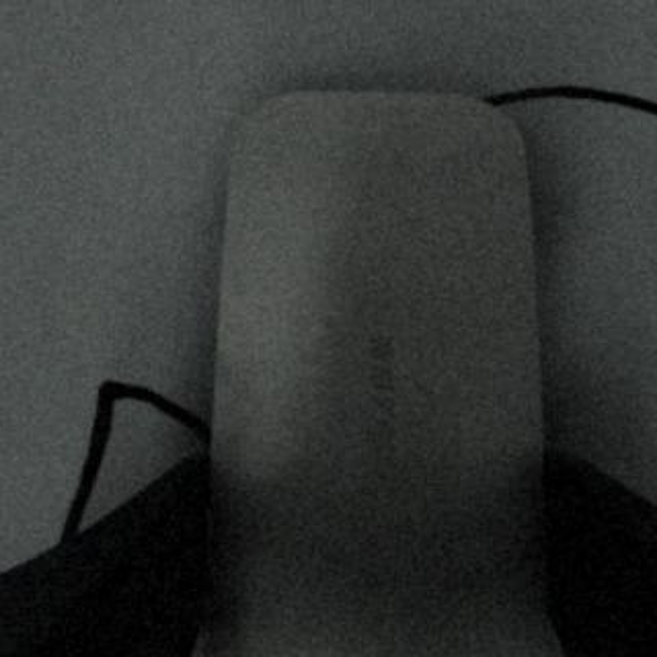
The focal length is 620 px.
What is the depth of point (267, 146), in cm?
12.4
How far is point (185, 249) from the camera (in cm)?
14.8
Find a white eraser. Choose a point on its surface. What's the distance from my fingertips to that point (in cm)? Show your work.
Where the fingertips would meet: pixel (376, 495), depth ≈ 11.9 cm
White eraser: pixel (341, 237), depth ≈ 11.7 cm
Ahead = object depth − fingertip depth = 11.7 − 11.9 = -0.2 cm
Right of the fingertips ≈ -0.7 cm
Down from the fingertips ≈ -4.9 cm
Straight-line distance = √(ahead² + right² + down²) = √((-0.2)² + (-0.7)² + (-4.9)²) = 5.0 cm
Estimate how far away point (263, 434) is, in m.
0.109
